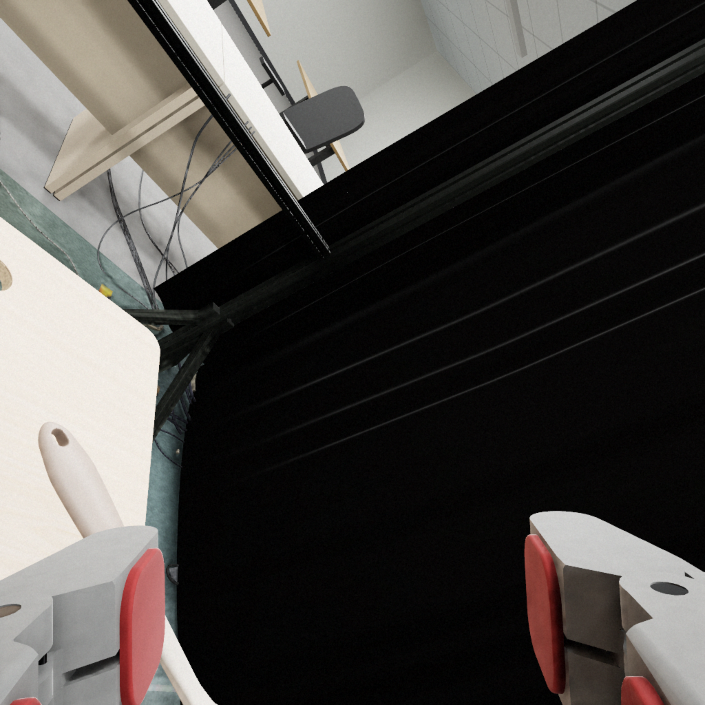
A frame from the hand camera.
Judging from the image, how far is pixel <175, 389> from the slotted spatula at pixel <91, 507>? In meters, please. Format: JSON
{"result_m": 1.38}
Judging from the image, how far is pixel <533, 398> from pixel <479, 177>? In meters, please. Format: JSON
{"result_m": 0.66}
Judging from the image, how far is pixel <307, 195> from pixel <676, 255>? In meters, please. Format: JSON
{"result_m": 1.10}
